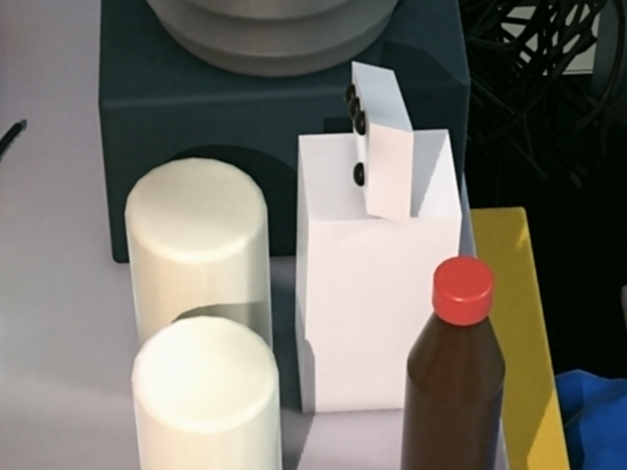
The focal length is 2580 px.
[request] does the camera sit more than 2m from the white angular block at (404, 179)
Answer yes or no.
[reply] No.
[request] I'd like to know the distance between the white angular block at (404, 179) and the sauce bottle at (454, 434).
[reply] They're about 0.16m apart.
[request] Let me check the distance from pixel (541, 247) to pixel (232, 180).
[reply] Close to 0.70m.
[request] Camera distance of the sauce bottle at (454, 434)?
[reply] It's roughly 1.56m from the lens.
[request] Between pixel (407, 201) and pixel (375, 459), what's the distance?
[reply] Close to 0.22m.
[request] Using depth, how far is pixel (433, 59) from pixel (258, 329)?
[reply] Close to 0.21m.
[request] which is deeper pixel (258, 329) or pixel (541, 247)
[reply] Pixel (541, 247) sits farther back.
